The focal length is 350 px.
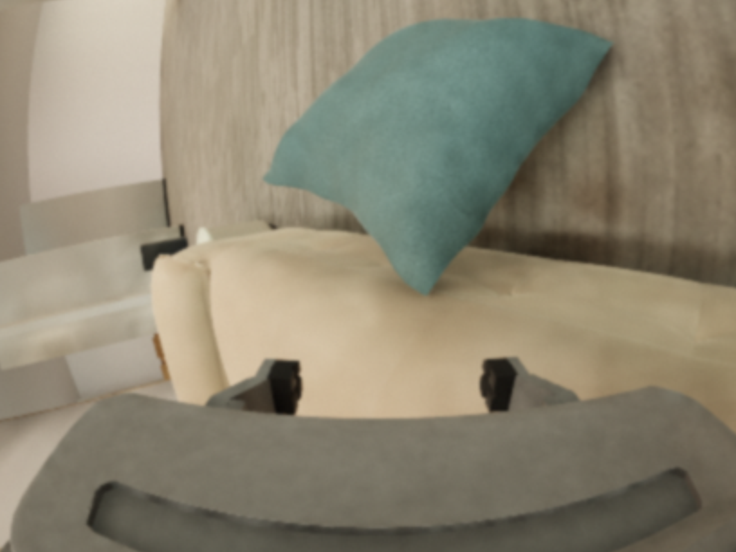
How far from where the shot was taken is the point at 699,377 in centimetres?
12.7

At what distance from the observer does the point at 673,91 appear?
0.28 m

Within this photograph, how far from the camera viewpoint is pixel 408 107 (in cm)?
34.0

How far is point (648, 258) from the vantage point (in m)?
0.36

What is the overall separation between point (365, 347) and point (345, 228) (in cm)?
68.5

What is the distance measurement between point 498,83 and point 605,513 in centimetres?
37.9

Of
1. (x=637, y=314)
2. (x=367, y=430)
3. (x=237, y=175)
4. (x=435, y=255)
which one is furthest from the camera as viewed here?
(x=237, y=175)

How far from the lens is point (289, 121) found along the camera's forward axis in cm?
110.0

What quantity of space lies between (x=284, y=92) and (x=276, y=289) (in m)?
0.94

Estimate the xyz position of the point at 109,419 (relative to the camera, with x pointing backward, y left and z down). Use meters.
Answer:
(-0.079, 0.078, 0.044)

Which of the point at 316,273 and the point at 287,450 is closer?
the point at 287,450

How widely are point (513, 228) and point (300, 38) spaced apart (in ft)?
3.04

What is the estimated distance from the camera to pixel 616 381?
0.16 m

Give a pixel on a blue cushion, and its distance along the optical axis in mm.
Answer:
[372,127], 370 mm

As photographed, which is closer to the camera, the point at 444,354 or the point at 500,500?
the point at 500,500

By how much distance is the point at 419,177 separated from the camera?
327 millimetres

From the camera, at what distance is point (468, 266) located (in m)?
0.41

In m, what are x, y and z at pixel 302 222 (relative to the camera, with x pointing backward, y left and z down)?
(-1.159, 0.223, -0.178)
